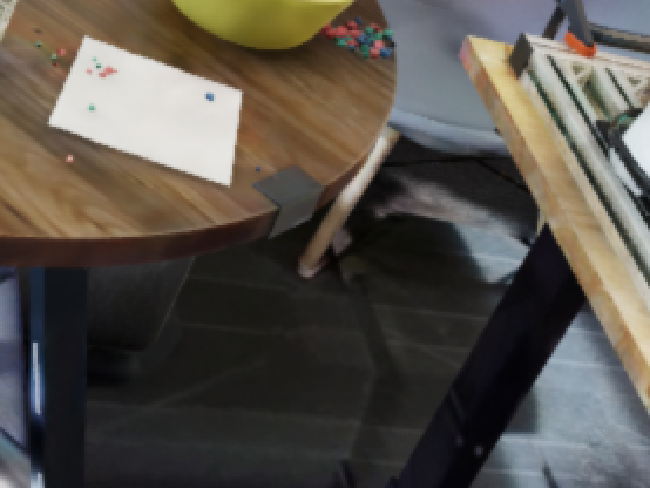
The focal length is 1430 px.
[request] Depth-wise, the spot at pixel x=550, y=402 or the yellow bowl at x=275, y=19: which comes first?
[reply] The yellow bowl at x=275, y=19
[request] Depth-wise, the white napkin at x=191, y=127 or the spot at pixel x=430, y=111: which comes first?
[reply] The white napkin at x=191, y=127
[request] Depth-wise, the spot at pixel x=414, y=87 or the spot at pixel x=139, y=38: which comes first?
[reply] The spot at pixel x=139, y=38
